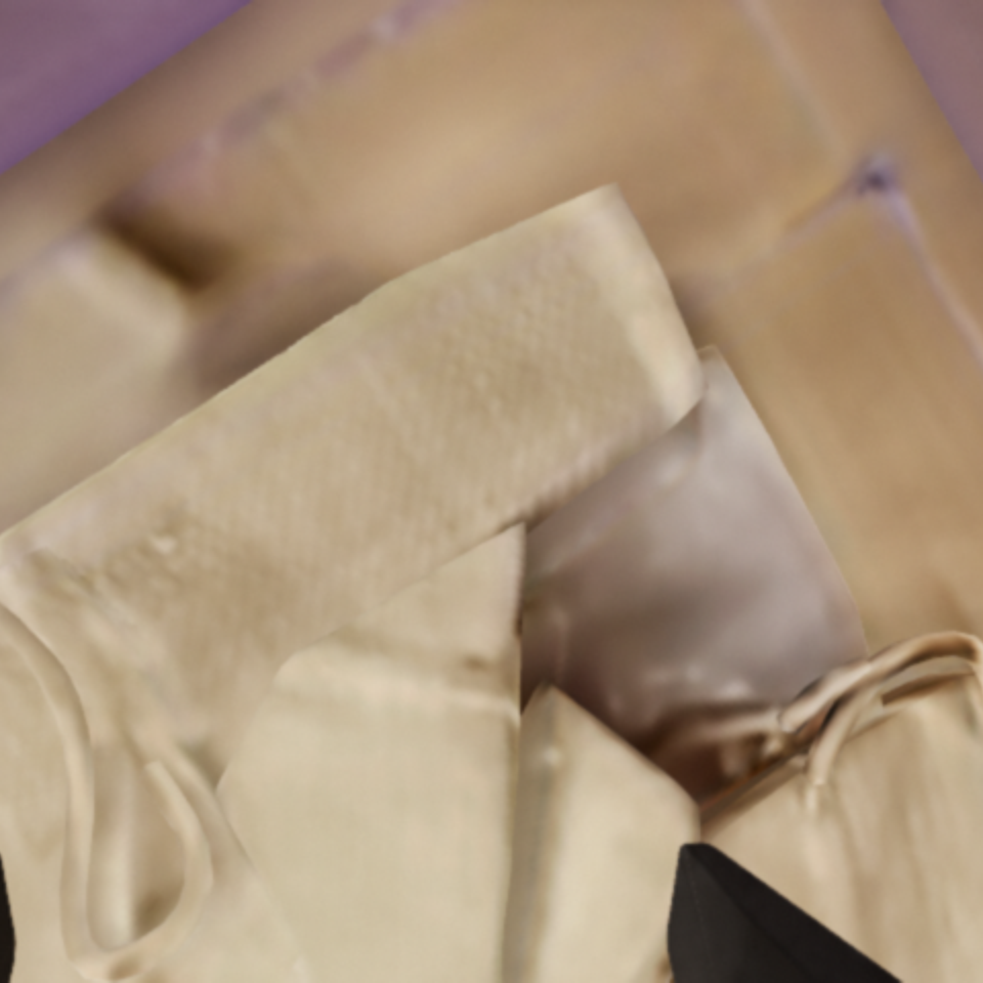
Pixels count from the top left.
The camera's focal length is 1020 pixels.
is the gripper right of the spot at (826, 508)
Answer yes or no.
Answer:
No.
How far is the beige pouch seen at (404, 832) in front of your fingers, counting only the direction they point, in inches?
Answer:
0.3 in along the approach axis.
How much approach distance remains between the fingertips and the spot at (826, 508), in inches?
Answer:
That'd be 1.9 in.
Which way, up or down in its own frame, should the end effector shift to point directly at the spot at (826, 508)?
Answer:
Shift up.
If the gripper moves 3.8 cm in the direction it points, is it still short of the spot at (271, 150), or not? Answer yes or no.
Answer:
Yes.
